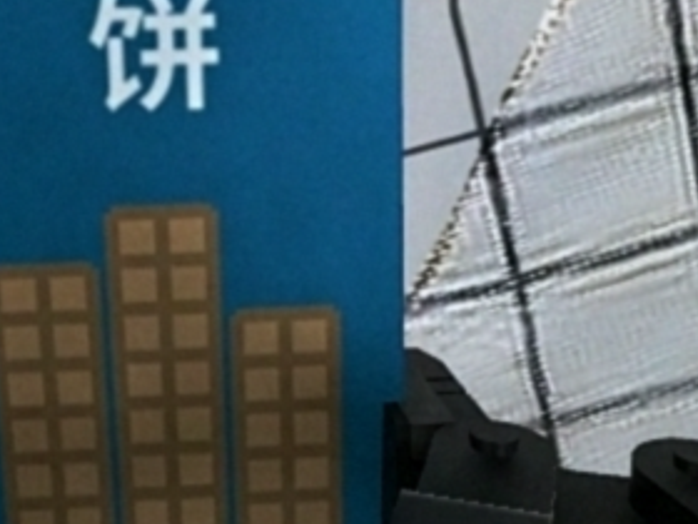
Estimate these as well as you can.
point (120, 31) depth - 11 centimetres
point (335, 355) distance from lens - 12 centimetres
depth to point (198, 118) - 11 centimetres
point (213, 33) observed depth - 11 centimetres
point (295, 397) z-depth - 12 centimetres
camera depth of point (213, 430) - 12 centimetres
